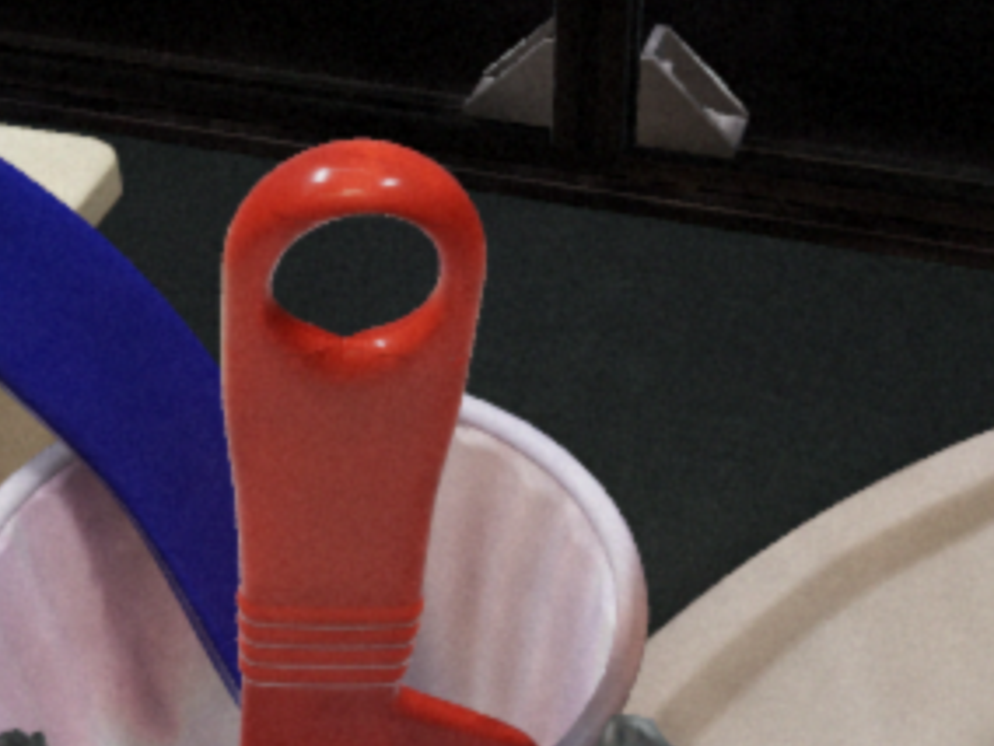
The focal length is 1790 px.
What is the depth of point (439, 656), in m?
0.312
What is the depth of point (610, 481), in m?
0.431
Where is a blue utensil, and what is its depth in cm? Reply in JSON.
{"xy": [176, 481], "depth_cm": 27.8}
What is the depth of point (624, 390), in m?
0.456
